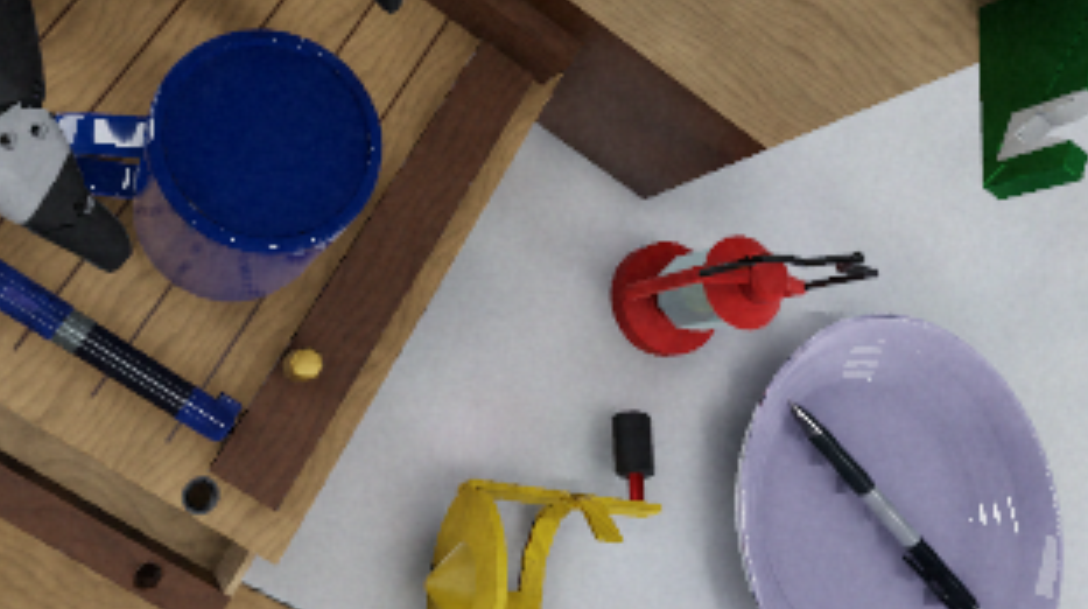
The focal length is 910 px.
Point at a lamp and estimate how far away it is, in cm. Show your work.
Position in the image: (673, 292)
Edges: (726, 238), (756, 328)
Apparent span = sqrt((756 - 726)**2 + (328 - 238)**2) = 95 px
Physical span ~ 4.0 cm
Depth = focal length * physical span / apparent span = 910 * 4.0 / 95 = 38.3 cm
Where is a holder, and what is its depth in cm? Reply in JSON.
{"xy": [470, 526], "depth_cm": 35.7}
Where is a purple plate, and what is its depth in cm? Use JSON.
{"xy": [932, 400], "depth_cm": 49.2}
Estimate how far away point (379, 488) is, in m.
0.391
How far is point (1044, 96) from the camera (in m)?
0.220
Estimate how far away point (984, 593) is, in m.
0.471
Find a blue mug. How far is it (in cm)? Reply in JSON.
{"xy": [229, 148], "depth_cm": 25.2}
